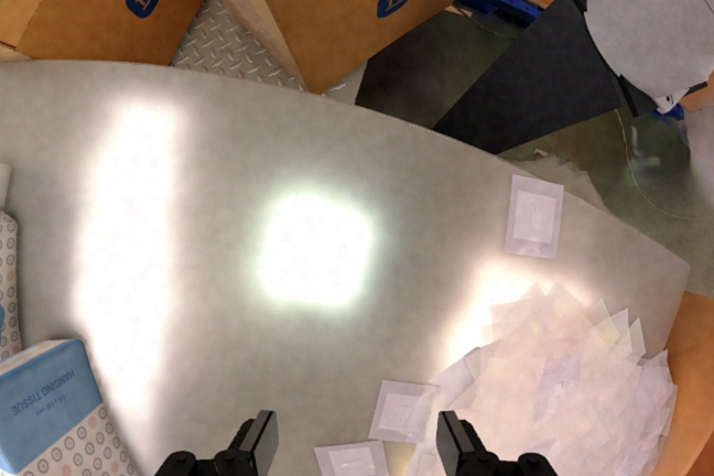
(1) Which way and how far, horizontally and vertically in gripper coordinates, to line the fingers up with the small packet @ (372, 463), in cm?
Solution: Right 1.4 cm, down 12.6 cm
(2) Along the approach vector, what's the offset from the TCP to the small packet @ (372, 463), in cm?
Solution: ~12.2 cm
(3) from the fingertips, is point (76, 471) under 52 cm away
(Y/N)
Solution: Y
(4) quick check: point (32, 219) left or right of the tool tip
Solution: Left
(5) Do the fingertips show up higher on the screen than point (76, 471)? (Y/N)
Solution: Y
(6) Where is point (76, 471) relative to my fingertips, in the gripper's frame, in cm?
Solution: Left 27.9 cm, down 13.1 cm, forward 3.6 cm
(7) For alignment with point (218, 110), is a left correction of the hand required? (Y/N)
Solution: Y
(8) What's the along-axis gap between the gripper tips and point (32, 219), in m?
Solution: ~0.110 m
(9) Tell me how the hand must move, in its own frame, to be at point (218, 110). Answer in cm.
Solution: Left 11.7 cm, up 19.9 cm, forward 10.9 cm
